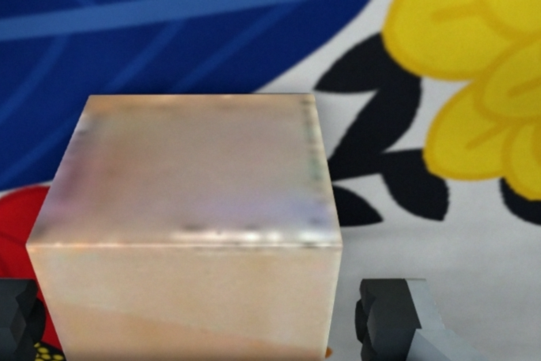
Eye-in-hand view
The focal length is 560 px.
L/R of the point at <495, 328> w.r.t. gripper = right
